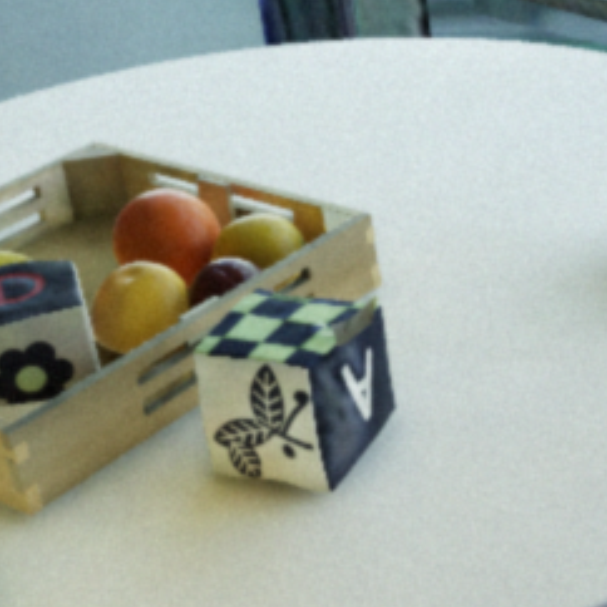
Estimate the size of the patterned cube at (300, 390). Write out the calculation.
Actual size ~ 11.4 cm
Endpoints: (198, 384), (393, 397)
Size in pixels = sqrt((393 - 198)**2 + (397 - 384)**2) = 195 px
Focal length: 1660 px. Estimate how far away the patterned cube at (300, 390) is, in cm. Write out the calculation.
Distance from the camera = focal length * actual size / size in pixels = 1660 * 11.4 / 195 = 97.0 cm
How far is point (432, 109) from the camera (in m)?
1.402
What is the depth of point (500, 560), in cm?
84.8
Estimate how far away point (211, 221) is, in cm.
111.9
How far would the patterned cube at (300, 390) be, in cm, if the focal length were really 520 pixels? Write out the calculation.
Distance from the camera = focal length * actual size / size in pixels = 520 * 11.4 / 195 = 30.4 cm
